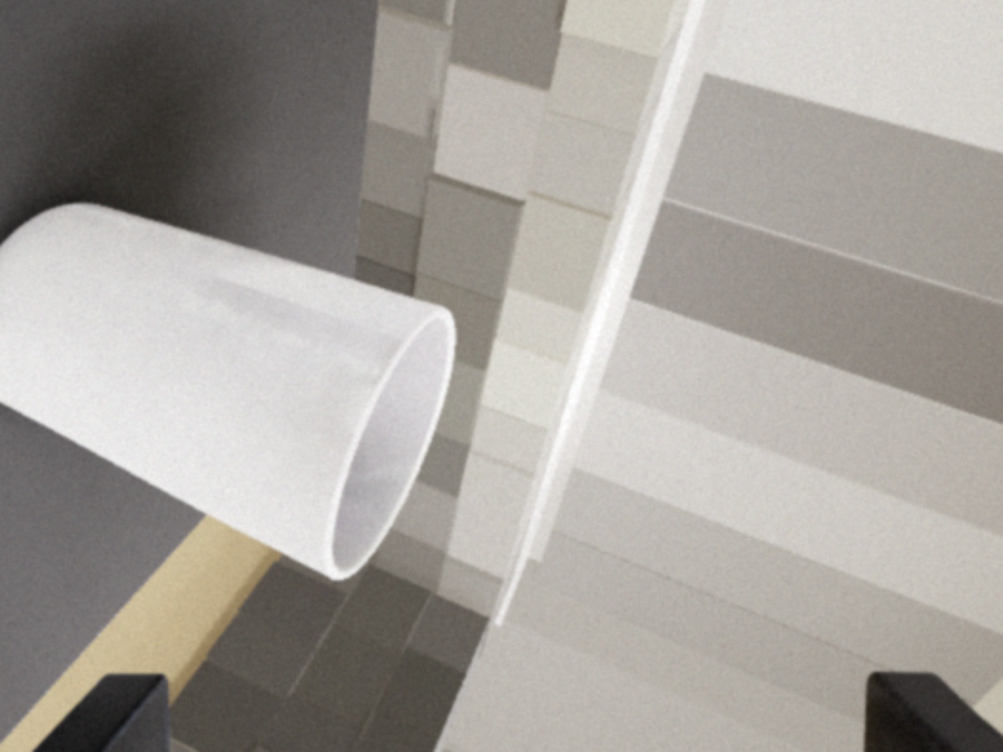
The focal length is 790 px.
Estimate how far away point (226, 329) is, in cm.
20.5
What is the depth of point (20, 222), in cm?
23.2
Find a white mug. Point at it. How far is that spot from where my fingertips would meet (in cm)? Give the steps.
Where the fingertips would meet: at (513, 699), depth ≈ 11.0 cm
White mug: at (348, 373), depth ≈ 19.6 cm
Ahead = object depth - fingertip depth = 19.6 - 11.0 = 8.6 cm
Right of the fingertips ≈ -3.7 cm
Down from the fingertips ≈ -3.8 cm
Straight-line distance = √(ahead² + right² + down²) = √(8.6² + (-3.7)² + (-3.8)²) = 10.1 cm
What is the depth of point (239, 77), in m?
0.311
